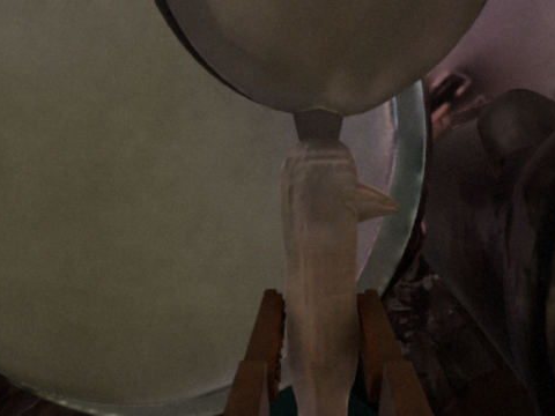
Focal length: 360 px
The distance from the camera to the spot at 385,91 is 113 mm.
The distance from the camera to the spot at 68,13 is 214 mm.
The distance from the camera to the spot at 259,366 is 94 mm.
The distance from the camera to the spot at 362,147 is 205 mm.
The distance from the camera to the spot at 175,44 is 205 mm.
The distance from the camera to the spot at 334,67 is 112 mm.
